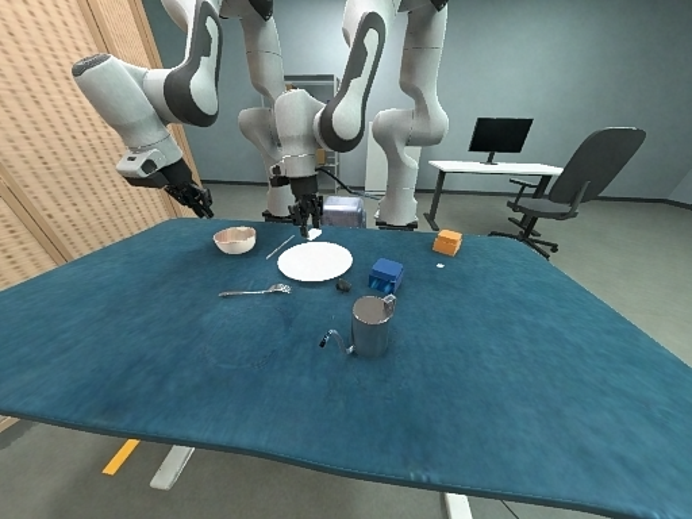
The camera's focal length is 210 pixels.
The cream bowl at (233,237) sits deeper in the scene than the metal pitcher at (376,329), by 36.7 cm.
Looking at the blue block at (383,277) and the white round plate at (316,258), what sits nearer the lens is the blue block.
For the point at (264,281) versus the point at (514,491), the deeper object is the point at (264,281).
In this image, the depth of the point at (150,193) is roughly 113.0 cm.
